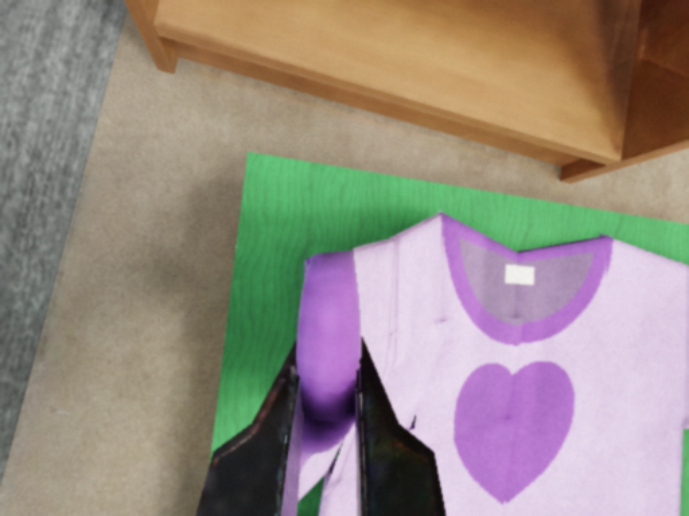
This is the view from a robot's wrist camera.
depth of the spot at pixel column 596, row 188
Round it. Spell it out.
Forty-two centimetres
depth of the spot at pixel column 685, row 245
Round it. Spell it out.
Thirty-three centimetres
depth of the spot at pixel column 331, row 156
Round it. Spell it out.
Thirty-six centimetres
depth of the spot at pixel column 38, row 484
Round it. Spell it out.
Thirty centimetres
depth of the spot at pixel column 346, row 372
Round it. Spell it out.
Eight centimetres
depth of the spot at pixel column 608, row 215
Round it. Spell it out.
Thirty-one centimetres
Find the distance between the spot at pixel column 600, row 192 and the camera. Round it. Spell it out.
Forty-two centimetres
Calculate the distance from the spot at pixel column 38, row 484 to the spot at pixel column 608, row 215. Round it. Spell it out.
Forty-eight centimetres
